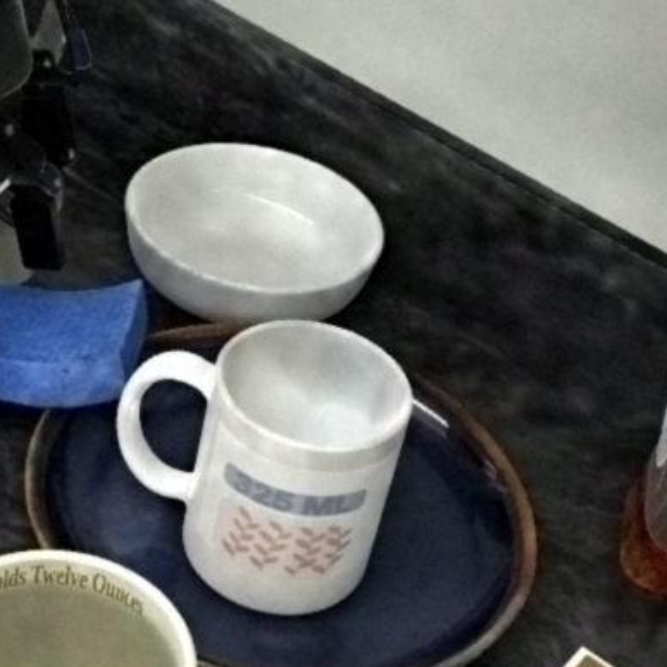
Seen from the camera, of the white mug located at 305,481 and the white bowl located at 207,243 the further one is the white bowl.
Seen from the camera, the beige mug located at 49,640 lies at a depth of 0.49 m.
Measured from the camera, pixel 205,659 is 0.60 m away.
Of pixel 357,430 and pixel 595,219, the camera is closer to pixel 357,430.
